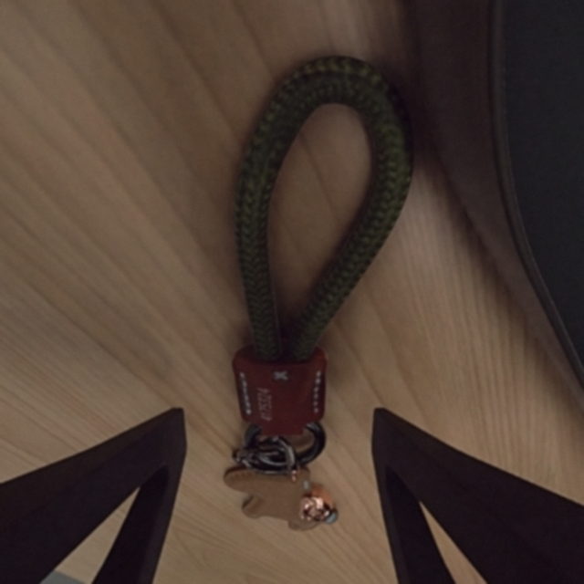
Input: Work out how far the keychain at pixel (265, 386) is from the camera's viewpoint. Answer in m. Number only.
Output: 0.098
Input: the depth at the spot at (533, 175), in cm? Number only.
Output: 7.2
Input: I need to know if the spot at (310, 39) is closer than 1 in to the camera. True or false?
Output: false
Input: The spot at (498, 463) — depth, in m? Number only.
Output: 0.141
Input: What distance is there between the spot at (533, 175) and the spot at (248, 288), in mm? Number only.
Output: 62
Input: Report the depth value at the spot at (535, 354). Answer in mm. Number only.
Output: 106
